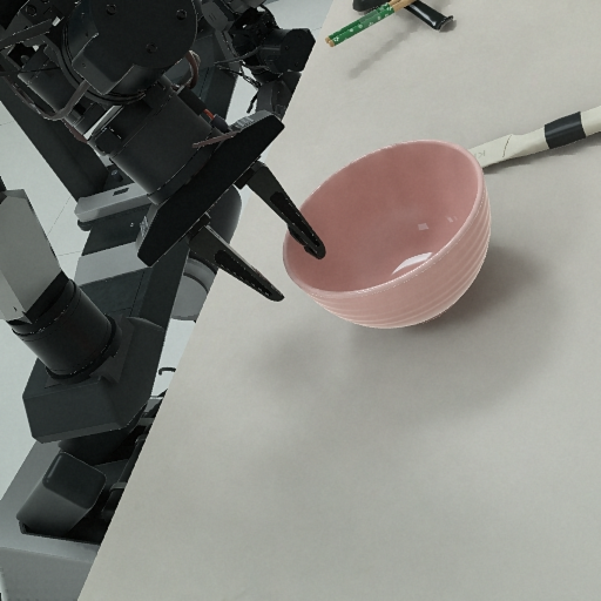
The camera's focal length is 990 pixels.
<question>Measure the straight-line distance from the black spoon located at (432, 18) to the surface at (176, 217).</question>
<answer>About 44.0 centimeters.</answer>
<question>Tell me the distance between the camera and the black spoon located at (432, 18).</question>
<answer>About 92.3 centimeters.</answer>
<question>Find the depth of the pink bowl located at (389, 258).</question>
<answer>About 70.7 centimeters.</answer>
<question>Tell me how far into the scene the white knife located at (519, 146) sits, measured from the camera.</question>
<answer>About 72.7 centimeters.</answer>
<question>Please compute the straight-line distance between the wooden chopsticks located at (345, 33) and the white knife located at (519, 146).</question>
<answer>About 27.0 centimeters.</answer>
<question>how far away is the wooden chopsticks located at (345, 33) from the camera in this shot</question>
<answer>About 92.7 centimeters.</answer>
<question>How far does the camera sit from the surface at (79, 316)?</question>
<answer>About 100.4 centimeters.</answer>
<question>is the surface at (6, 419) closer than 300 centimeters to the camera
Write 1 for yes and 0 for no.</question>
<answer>1</answer>
